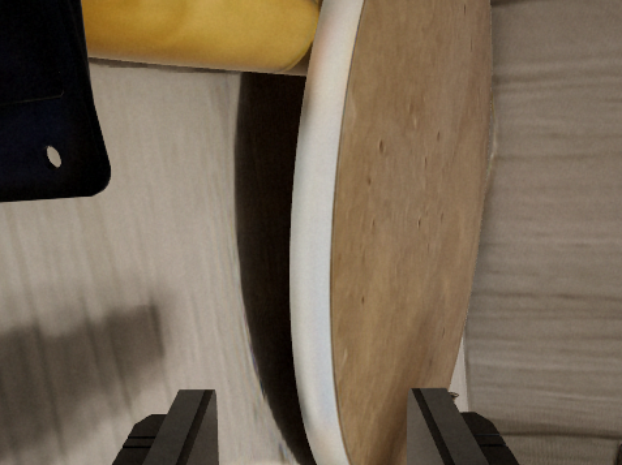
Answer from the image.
Q1. Robot, is the round tabletop @ 374,106 under 27 centimeters from your finger tips?
A1. yep

Q2. Is the surface at 507,305 leftward or rightward of the gripper?
A2. right

Q3. How far does the TCP still need to travel forward to reach the level of the surface at 507,305 (centimetres)?
A3. 36.4 centimeters

Q4. What's the range from the camera to the surface at 59,373 (centimetres)?
A4. 19.7 centimeters

